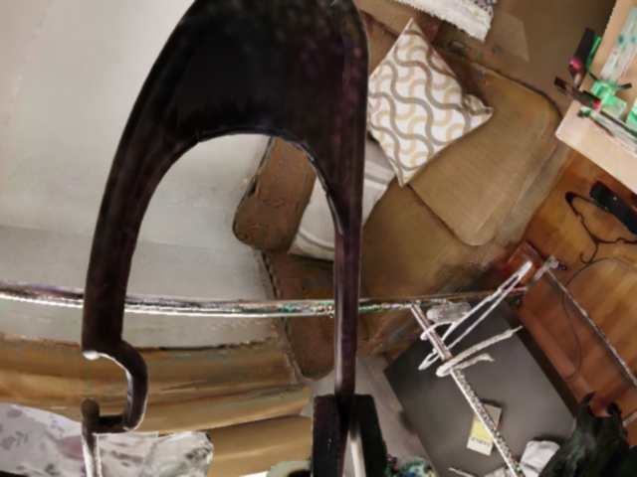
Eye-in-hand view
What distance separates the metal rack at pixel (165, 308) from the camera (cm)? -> Approximately 35.4 cm.
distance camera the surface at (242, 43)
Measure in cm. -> Its depth is about 5.3 cm.
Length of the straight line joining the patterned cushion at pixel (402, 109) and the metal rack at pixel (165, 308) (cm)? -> Looks like 92.3 cm.
